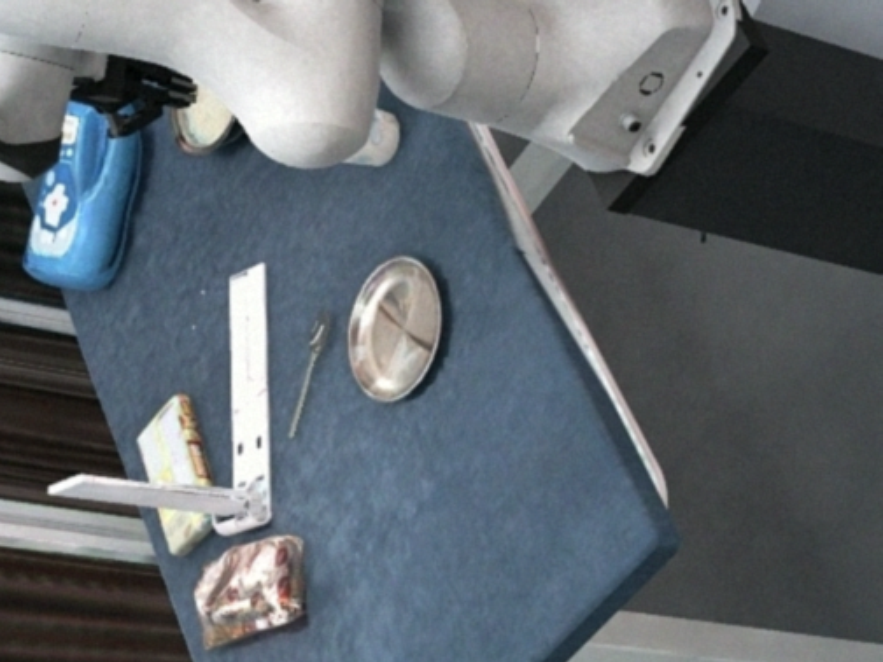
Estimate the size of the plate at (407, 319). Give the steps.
Real span ≈ 13.9 cm
Opposite edges: (371, 398), (417, 259)
Span in the image = √((417 - 371)² + (398 - 259)²) = 146 px
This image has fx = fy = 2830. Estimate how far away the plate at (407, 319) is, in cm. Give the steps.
Depth = focal length × real span / span in the image = 2830 × 13.9 / 146 = 269.4 cm
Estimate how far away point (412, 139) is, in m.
2.713
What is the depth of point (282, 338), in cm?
283.3
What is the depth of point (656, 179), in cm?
243.3
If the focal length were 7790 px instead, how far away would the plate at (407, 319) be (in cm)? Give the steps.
Depth = focal length × real span / span in the image = 7790 × 13.9 / 146 = 741.7 cm
